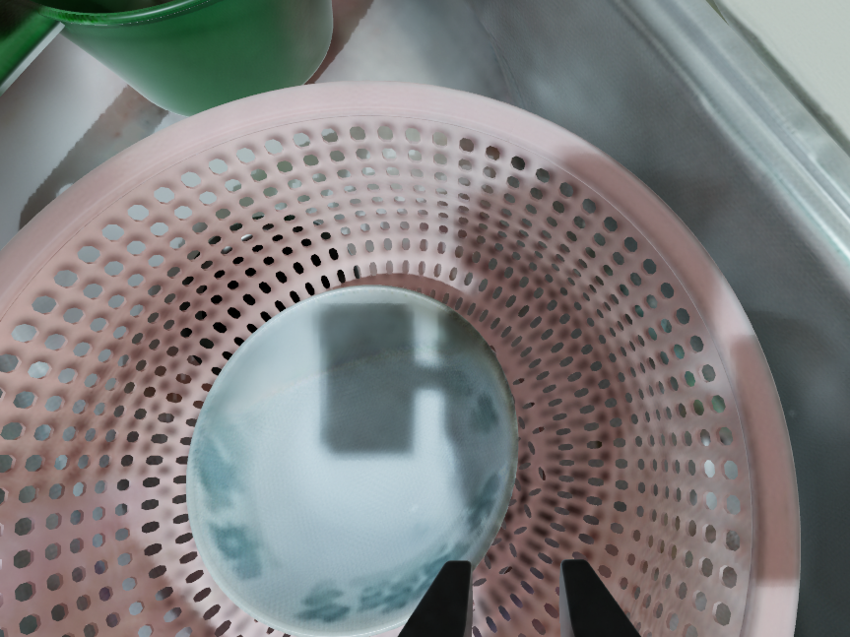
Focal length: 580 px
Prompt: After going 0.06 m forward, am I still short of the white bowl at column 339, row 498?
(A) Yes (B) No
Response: A

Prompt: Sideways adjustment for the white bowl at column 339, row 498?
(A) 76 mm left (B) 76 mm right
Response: A

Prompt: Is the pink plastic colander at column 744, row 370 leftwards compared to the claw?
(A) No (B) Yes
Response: A

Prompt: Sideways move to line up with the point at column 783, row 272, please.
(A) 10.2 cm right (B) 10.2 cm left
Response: A

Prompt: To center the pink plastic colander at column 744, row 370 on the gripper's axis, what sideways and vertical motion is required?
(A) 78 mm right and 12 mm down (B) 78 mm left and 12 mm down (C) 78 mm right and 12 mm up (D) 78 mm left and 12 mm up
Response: A

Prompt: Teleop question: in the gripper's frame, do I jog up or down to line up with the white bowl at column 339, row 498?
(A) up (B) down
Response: B

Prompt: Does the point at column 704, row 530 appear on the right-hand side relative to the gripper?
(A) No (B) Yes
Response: B

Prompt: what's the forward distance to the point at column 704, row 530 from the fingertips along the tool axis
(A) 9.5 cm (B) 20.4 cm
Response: A

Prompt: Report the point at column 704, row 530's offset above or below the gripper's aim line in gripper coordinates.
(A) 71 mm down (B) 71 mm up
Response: A

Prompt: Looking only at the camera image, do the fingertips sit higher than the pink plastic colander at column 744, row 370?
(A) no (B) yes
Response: A

